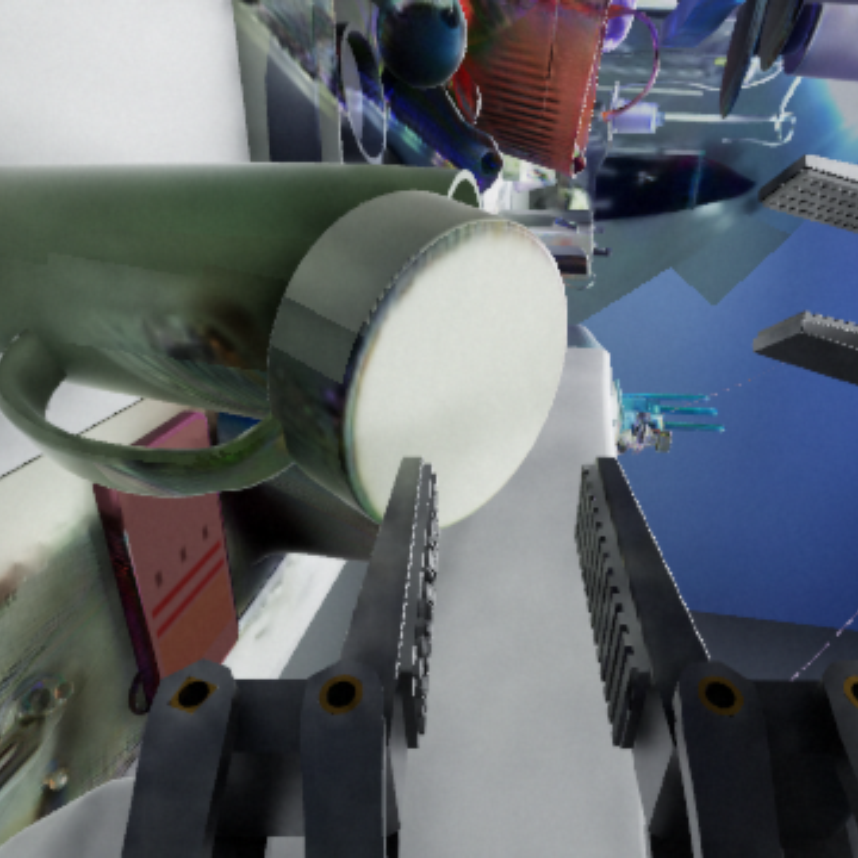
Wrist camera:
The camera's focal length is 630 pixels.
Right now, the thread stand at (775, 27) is 14.1 inches from the gripper tips.
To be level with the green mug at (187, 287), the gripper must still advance 2.4 inches.
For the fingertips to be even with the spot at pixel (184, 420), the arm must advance 6.6 inches.
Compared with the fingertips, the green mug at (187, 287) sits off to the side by 3.6 inches to the left.
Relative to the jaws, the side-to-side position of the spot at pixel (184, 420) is 6.3 inches to the left.
